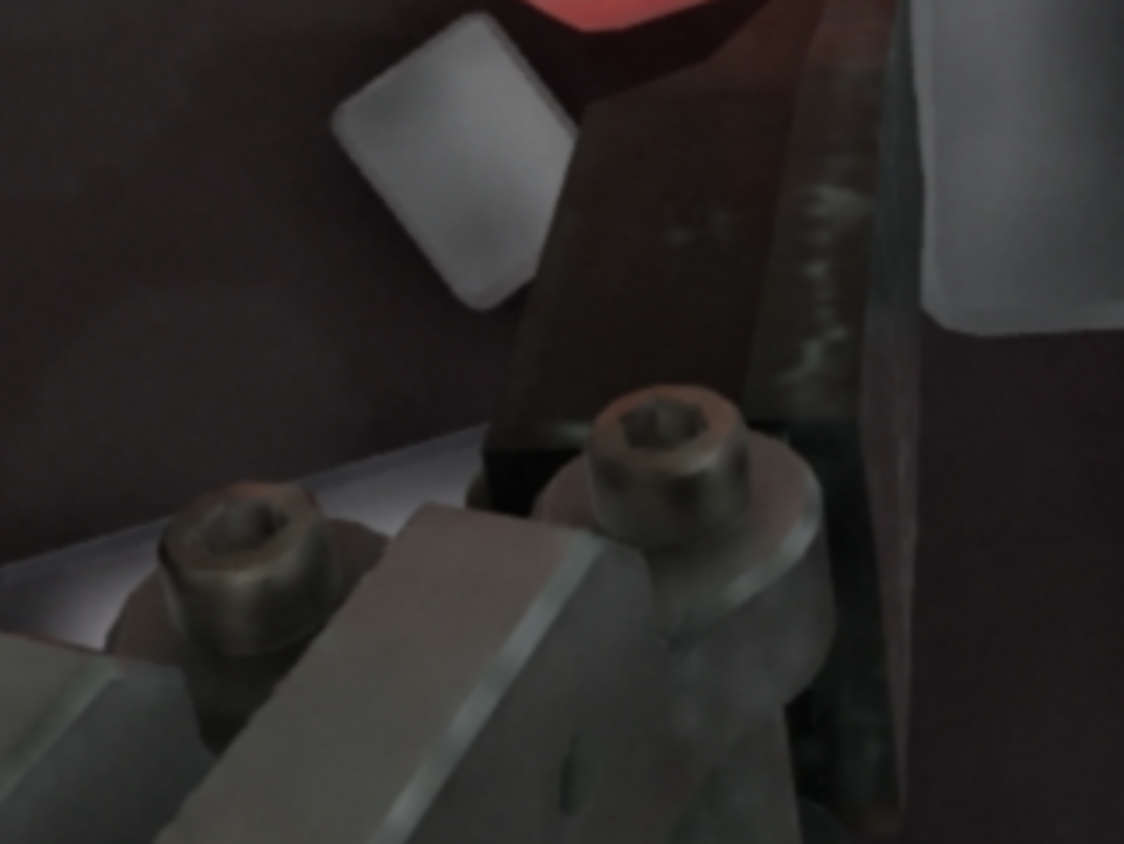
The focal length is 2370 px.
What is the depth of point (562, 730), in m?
0.064
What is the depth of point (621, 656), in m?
0.067
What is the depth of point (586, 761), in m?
0.065
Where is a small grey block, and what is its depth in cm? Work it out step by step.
Position in the image: (456, 152)
Edges: (399, 219), (556, 101)
Apparent span = sqrt((556 - 399)^2 + (219 - 101)^2) = 196 px
Real span ≈ 1.7 cm
Depth = focal length * real span / apparent span = 2370 * 1.7 / 196 = 20.6 cm
